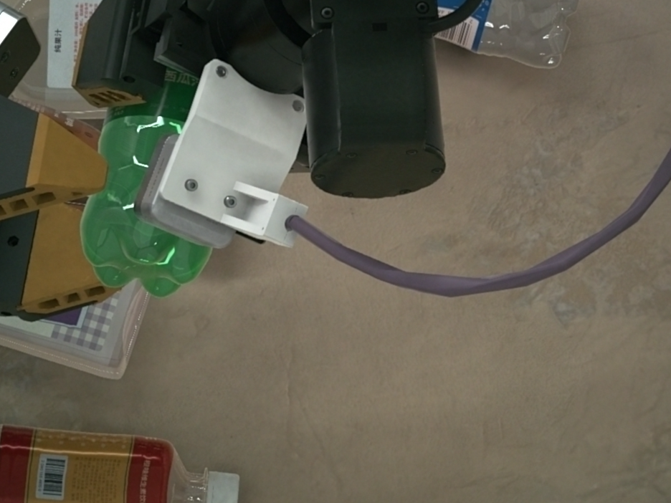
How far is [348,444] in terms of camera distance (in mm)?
1392

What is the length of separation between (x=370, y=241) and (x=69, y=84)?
0.601 feet

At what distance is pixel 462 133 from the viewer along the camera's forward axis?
1.437 metres

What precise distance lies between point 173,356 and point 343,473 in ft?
0.361

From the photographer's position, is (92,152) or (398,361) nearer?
(92,152)

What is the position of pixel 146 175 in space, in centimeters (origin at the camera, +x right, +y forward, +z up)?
(-8.4, 115.5, 3.4)

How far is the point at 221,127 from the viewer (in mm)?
1141

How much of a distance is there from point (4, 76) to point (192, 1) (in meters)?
0.122

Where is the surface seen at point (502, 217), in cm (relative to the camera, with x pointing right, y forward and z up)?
(9.1, 142.6, 1.9)

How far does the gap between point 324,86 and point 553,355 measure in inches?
14.91

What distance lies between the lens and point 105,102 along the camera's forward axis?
47.87 inches

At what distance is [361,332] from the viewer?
4.615ft

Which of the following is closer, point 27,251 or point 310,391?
point 27,251

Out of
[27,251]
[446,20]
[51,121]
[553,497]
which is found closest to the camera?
[446,20]

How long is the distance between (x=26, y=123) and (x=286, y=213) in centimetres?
12.3

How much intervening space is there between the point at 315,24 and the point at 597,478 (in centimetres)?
42.6

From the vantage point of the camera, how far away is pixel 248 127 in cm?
114.8

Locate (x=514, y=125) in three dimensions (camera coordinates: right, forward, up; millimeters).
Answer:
(99, 1440, 69)

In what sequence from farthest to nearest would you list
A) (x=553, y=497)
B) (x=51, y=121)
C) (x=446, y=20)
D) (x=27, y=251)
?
1. (x=553, y=497)
2. (x=27, y=251)
3. (x=51, y=121)
4. (x=446, y=20)

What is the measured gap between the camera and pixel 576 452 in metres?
1.397

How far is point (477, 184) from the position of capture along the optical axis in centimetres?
143.0

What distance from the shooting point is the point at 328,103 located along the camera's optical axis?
106.9cm
